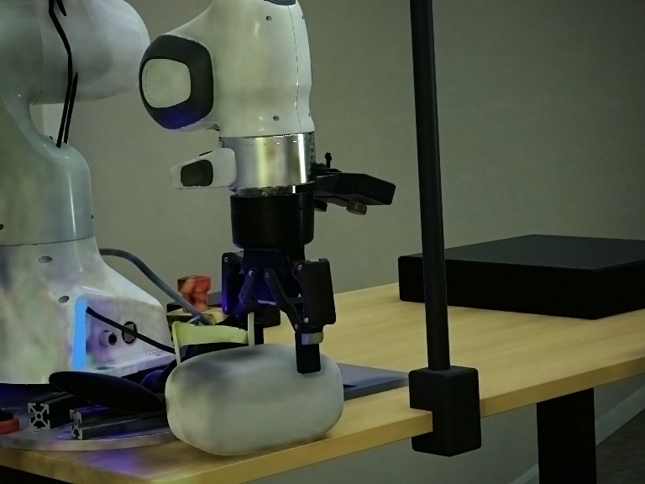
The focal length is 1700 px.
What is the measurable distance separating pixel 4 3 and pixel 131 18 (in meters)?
0.130

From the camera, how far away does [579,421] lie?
8.286 ft

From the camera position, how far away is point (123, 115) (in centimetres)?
296.9

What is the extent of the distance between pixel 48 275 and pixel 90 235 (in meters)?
0.065

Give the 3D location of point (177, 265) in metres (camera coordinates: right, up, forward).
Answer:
(-0.266, -0.044, 3.130)

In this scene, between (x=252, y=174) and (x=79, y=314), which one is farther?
(x=79, y=314)

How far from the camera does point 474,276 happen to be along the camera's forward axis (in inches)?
90.79

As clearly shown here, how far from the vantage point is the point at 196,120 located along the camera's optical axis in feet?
5.117

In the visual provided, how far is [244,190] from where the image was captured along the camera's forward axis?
1537 mm

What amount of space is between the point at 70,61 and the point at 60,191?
0.427 feet

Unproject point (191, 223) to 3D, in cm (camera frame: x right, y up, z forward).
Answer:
(-24.5, 3.4, 317.6)

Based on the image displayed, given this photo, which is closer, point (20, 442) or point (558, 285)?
point (20, 442)

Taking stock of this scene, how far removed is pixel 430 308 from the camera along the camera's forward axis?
66.12 inches

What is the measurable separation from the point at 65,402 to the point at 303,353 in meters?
0.265

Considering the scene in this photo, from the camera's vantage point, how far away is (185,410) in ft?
4.958

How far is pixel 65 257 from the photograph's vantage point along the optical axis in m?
1.723

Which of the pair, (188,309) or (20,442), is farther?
(188,309)

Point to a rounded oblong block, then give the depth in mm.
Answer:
(243, 418), 1515 mm
